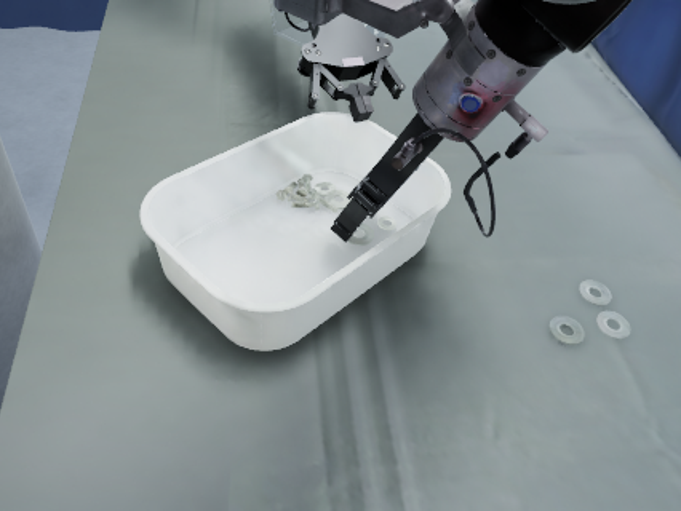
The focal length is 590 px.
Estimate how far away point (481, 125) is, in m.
0.39
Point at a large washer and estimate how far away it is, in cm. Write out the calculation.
Position in the image: (574, 340)
Edge pixels: (554, 317), (579, 343)
Apparent size = sqrt((579 - 554)^2 + (343 - 317)^2) = 36 px
Real size: about 2.9 cm
Distance from the camera = focal length * real size / apparent size = 590 * 2.9 / 36 = 47.5 cm
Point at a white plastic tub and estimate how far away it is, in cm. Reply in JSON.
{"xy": [261, 269], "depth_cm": 49.2}
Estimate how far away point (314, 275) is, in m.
0.50
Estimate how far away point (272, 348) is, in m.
0.43
